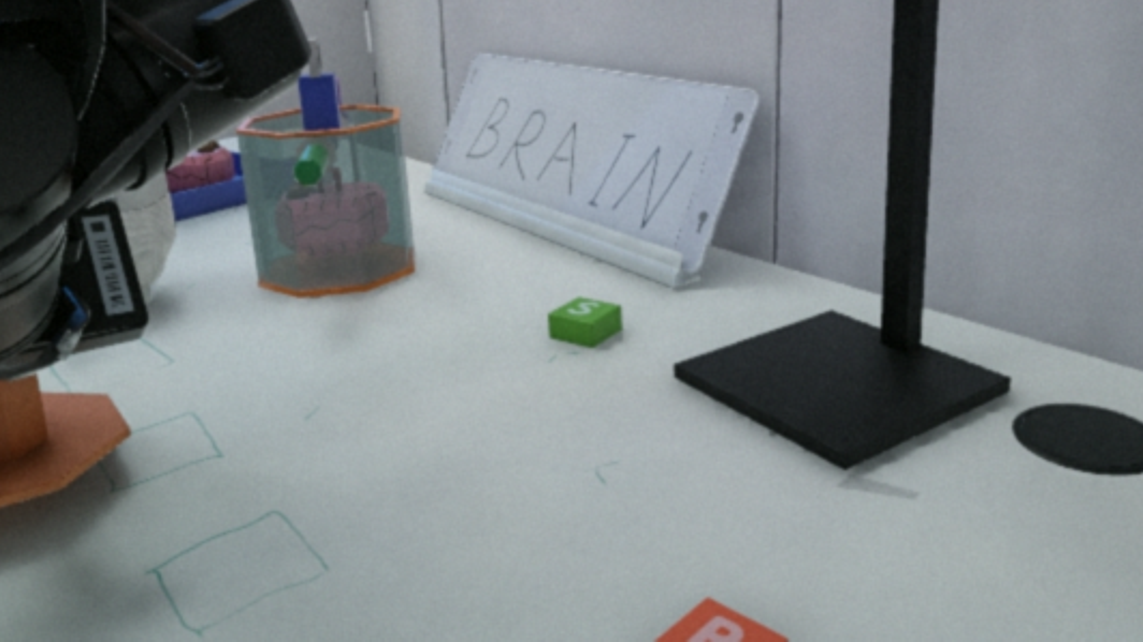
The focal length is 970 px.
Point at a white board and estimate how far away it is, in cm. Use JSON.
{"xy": [553, 162], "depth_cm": 73.3}
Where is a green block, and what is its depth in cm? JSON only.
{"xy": [596, 329], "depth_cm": 51.3}
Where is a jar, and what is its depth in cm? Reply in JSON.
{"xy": [368, 217], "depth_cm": 60.1}
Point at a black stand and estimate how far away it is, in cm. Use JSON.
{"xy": [866, 378], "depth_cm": 44.6}
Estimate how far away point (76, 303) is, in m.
0.316
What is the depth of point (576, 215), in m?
0.693
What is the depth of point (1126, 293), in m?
0.477
